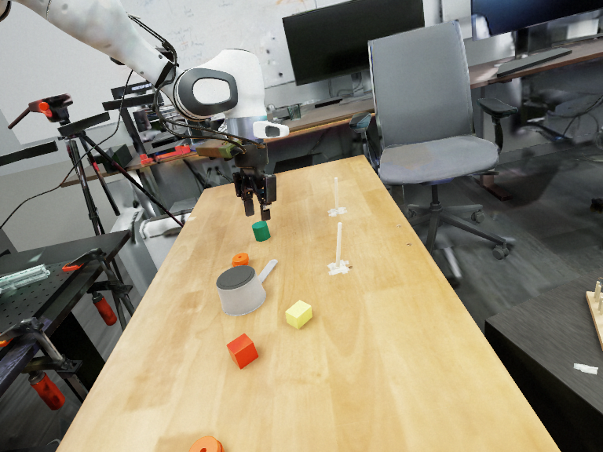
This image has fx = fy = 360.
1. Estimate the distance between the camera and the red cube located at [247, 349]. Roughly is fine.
53 centimeters
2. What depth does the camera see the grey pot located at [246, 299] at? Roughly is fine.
64 centimeters
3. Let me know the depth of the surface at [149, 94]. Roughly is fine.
101 centimeters
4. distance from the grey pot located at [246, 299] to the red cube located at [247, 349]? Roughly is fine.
12 centimeters
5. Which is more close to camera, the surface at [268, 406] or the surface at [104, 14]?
the surface at [268, 406]
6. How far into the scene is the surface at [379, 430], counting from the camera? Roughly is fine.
41 centimeters
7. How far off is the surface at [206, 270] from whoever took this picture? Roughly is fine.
82 centimeters
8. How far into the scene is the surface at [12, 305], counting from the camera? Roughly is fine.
73 centimeters
